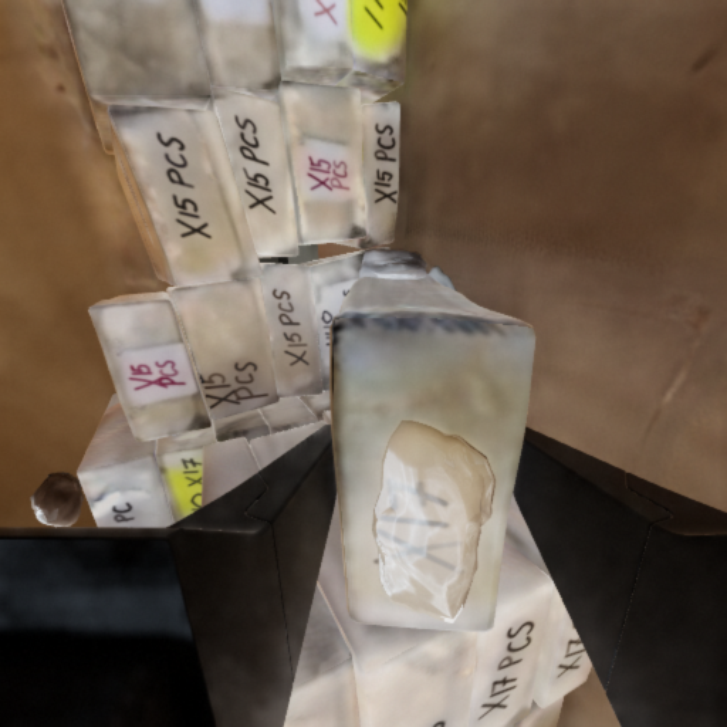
depth of the packet at 195,244 (cm) ... 22.0
how much farther the spot at 232,46 is than the spot at 385,436 (cm) ... 11.7
farther one between the spot at 323,78 and the spot at 340,605 ... spot at 323,78
